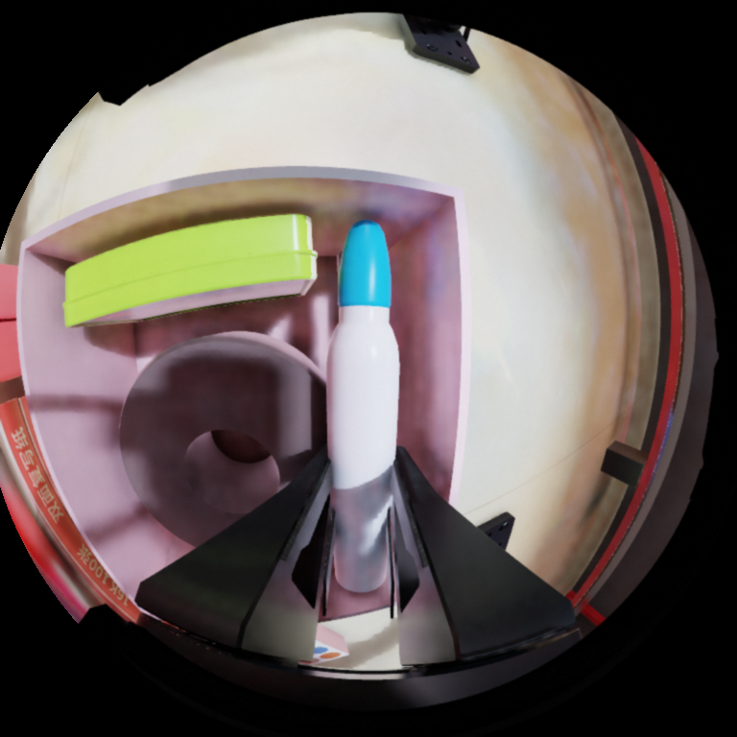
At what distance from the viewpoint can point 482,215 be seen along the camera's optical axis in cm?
15.7

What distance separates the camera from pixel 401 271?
0.357 ft

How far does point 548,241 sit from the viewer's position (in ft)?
0.594

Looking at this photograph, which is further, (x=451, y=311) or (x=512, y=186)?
(x=512, y=186)

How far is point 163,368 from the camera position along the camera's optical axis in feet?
0.248

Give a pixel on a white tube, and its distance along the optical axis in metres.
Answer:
(363, 434), 0.075 metres

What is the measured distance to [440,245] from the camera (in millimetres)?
73

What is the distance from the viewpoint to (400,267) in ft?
0.359

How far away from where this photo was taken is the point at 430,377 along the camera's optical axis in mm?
91

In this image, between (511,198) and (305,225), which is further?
(511,198)

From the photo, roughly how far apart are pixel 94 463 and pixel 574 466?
1.431 feet

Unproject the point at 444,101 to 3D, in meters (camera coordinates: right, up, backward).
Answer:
(0.062, 0.217, -0.132)

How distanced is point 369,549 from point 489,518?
19.9cm

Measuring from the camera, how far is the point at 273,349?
0.088 m

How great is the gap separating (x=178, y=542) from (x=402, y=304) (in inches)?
7.16

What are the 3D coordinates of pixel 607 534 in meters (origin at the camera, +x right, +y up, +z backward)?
(0.740, -0.514, -0.466)

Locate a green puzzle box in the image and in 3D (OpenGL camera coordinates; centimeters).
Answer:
(140, 273), at (-6.5, 2.7, -5.3)

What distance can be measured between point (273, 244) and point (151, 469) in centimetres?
9.9

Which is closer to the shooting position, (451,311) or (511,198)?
(451,311)
